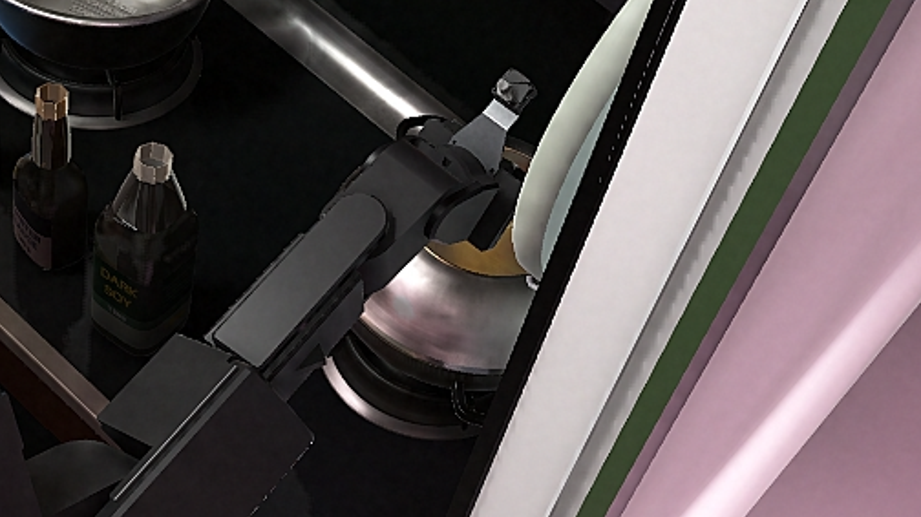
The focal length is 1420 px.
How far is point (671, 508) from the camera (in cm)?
112.6
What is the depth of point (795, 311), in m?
0.963
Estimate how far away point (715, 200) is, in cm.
68.6
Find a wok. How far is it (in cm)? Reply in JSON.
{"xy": [388, 355], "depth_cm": 121.5}
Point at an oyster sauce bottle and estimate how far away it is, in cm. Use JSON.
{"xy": [57, 187], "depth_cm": 126.0}
